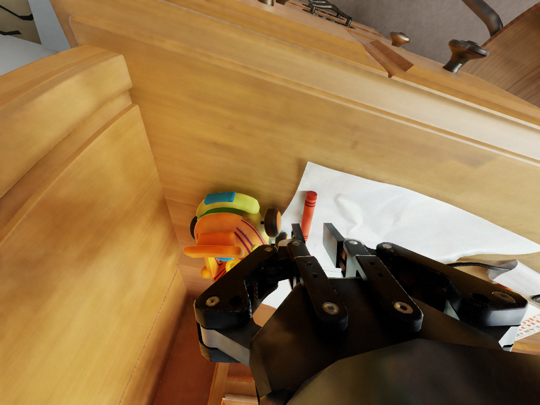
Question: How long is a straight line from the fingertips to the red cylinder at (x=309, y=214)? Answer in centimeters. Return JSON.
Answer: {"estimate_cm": 1.8}

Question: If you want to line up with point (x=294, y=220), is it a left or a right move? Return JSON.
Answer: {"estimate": "left"}

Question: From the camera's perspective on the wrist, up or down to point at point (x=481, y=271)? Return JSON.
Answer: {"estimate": "down"}

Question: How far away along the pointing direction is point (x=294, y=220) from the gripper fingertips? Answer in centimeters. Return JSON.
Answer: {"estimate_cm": 3.2}

